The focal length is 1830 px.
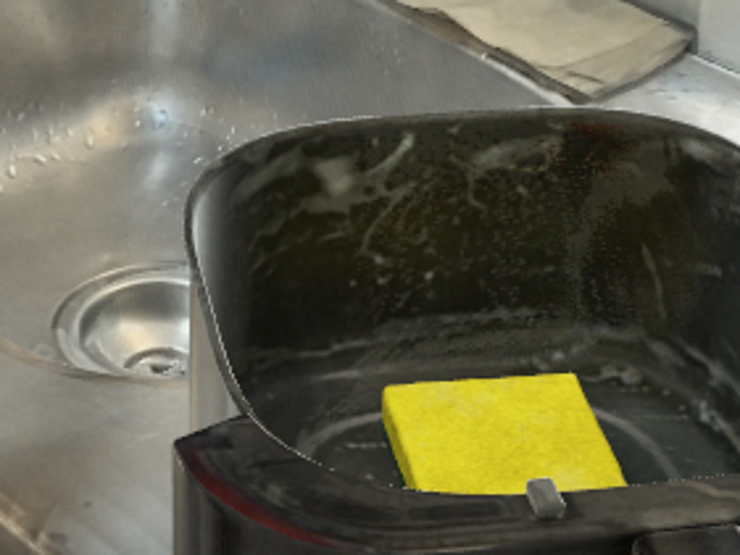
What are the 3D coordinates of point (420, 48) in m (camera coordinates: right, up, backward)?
(0.029, 0.133, -1.064)

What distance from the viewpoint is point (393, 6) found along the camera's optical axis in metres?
1.074

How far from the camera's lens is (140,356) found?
108.5cm

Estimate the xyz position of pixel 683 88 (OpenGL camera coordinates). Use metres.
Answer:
(0.171, 0.104, -1.003)

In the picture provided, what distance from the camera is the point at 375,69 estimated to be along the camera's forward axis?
3.577 feet

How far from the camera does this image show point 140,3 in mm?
1179

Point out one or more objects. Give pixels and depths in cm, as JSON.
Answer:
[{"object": "black air fryer basket", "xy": [633, 235], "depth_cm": 76.0}]

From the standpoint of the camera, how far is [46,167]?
3.824 ft

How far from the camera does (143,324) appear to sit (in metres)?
1.092

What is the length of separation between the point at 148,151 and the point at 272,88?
0.326 feet

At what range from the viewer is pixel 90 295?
3.530ft

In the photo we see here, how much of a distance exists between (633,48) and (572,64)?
0.040 m

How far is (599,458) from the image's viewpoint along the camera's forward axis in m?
0.698
